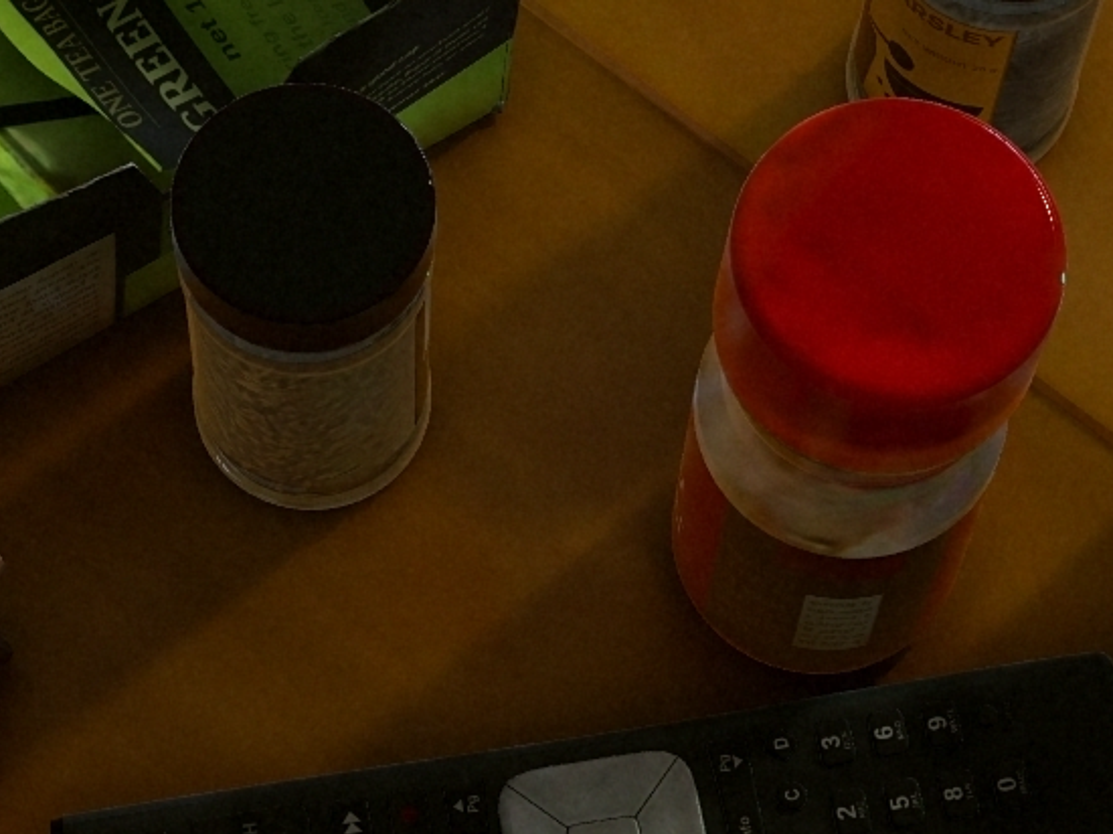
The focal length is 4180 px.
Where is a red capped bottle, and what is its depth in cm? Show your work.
Pixel: (812, 569)
Edges: (677, 479), (961, 565)
Size in pixels = sqrt((961 - 677)^2 + (565 - 479)^2) = 297 px
Physical size: about 5.2 cm
Distance from the camera = focal length * physical size / size in pixels = 4180 * 5.2 / 297 = 73.2 cm
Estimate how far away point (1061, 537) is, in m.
0.77
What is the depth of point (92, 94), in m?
0.75
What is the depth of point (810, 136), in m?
0.65
